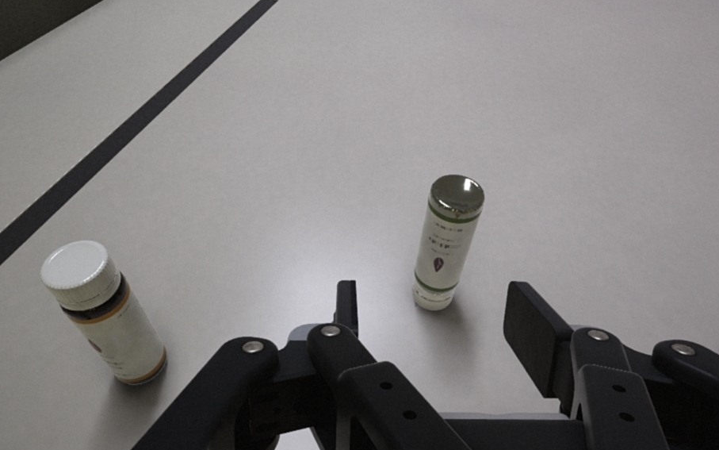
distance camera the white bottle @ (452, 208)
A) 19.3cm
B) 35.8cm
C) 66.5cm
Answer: A
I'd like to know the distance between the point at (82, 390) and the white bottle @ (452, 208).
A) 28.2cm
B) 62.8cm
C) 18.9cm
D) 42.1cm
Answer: C
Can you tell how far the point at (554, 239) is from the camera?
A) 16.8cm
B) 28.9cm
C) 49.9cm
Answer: B
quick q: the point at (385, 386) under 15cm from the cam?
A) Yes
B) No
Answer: A
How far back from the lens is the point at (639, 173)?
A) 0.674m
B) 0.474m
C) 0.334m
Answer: C
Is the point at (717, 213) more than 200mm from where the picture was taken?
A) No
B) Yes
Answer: B
